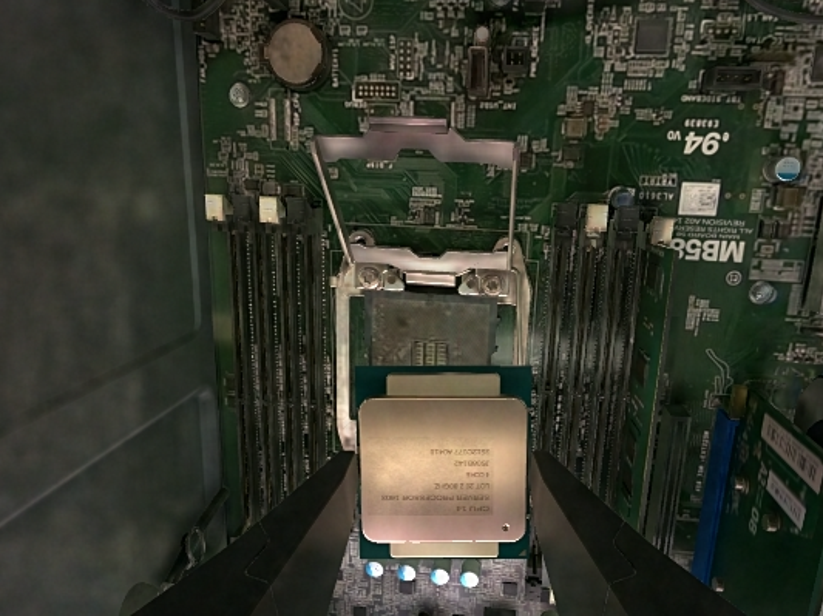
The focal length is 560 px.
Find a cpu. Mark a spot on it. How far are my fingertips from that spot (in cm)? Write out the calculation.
Where the fingertips would meet: at (450, 460), depth ≈ 14.5 cm
Cpu: at (450, 446), depth ≈ 14.1 cm
Ahead = object depth - fingertip depth = 14.1 - 14.5 = -0.4 cm
Right of the fingertips ≈ 0.0 cm
Down from the fingertips ≈ -0.4 cm
Total distance = √(ahead² + right² + down²) = √((-0.4)² + 0.0² + (-0.4)²) = 0.6 cm
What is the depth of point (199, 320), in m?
0.23
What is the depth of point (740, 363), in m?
0.21
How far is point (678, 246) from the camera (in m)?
0.20
